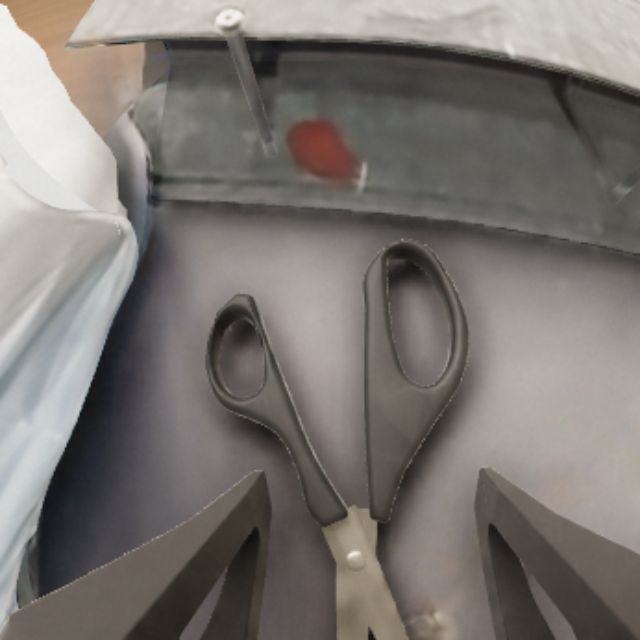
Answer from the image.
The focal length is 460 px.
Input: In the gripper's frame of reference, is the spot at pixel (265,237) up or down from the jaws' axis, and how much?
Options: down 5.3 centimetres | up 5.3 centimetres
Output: up 5.3 centimetres
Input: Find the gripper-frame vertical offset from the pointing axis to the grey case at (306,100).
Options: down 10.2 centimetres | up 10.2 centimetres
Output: up 10.2 centimetres
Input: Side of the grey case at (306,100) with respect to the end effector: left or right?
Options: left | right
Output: left
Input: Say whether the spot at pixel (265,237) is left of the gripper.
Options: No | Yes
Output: Yes
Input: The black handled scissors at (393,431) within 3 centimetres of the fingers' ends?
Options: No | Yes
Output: Yes
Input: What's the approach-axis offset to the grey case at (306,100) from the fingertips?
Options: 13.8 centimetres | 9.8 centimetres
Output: 9.8 centimetres
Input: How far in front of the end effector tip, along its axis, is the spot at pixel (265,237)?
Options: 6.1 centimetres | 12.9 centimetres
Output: 6.1 centimetres
